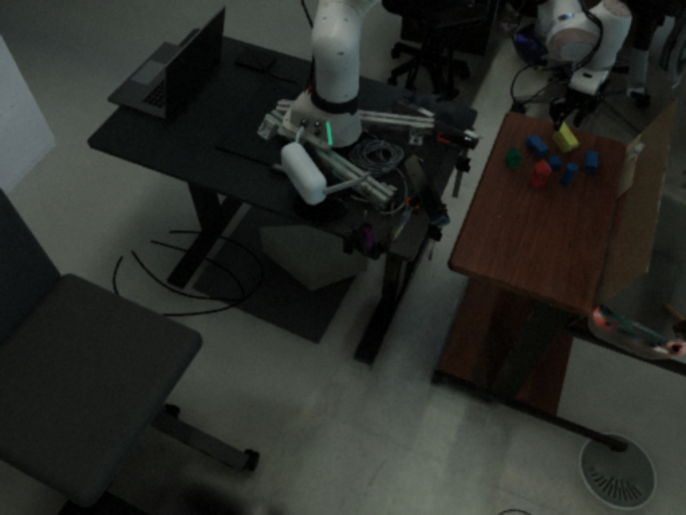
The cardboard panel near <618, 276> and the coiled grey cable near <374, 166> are 67 cm apart.
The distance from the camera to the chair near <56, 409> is 148 cm.
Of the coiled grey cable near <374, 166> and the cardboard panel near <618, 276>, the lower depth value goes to the cardboard panel.
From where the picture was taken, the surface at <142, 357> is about 156 cm away.
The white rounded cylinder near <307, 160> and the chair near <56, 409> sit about 88 cm from each other.
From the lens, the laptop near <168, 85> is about 163 cm away.
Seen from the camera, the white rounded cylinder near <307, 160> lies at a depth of 145 cm.
